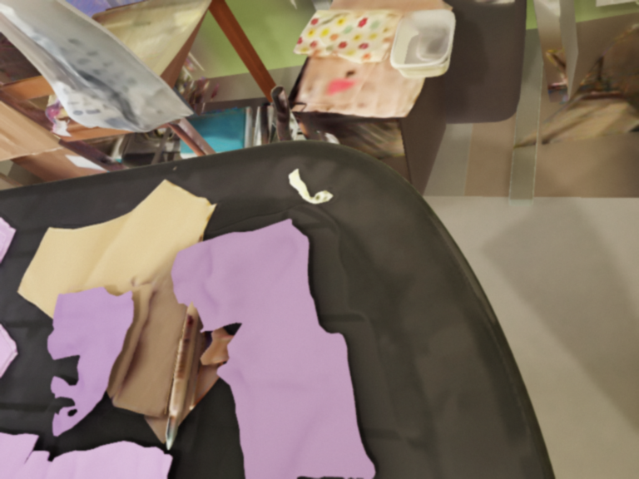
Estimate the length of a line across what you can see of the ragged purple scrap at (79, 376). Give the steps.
Real span ≈ 13.5 cm
Edges: (67, 429), (100, 287)
Span in the image = sqrt((100 - 67)^2 + (429 - 287)^2) = 146 px
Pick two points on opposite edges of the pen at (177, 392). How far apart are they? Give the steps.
Real span ≈ 12.1 cm
Edges: (168, 449), (193, 305)
Span in the image = sqrt((193 - 168)^2 + (449 - 305)^2) = 146 px
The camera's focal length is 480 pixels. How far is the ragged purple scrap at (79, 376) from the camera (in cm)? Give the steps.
Depth = focal length * real span / span in the image = 480 * 13.5 / 146 = 44.4 cm
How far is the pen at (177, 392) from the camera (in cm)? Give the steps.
Depth = focal length * real span / span in the image = 480 * 12.1 / 146 = 39.8 cm
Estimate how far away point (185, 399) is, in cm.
41.3
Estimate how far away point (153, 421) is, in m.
0.420
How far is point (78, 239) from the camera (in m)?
0.541
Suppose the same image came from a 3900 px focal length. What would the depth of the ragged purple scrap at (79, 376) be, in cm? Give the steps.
Depth = focal length * real span / span in the image = 3900 * 13.5 / 146 = 360.6 cm
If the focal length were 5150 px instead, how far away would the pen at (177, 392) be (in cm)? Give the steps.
Depth = focal length * real span / span in the image = 5150 * 12.1 / 146 = 426.8 cm
